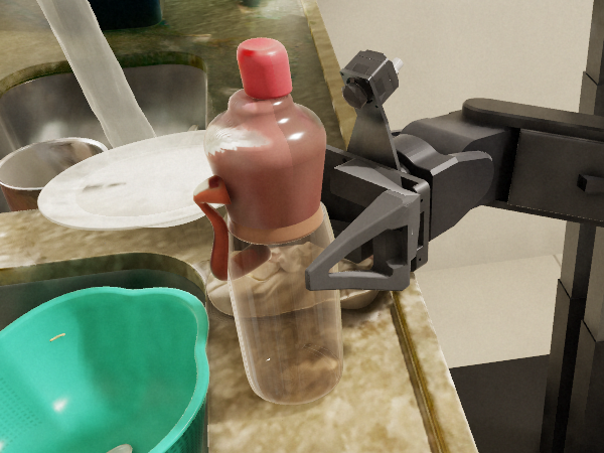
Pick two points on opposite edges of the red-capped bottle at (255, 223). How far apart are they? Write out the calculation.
Physical span ≈ 7.0 cm
Edge pixels: (212, 227), (329, 217)
Apparent span = √((329 - 212)² + (227 - 217)²) = 117 px
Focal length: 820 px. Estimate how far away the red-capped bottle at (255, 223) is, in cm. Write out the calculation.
Distance from the camera = focal length × physical span / apparent span = 820 × 7.0 / 117 = 49.1 cm
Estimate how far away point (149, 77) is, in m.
1.15
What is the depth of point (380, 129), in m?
0.55
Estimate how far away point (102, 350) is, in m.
0.74
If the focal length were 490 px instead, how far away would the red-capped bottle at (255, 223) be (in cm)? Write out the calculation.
Distance from the camera = focal length × physical span / apparent span = 490 × 7.0 / 117 = 29.3 cm
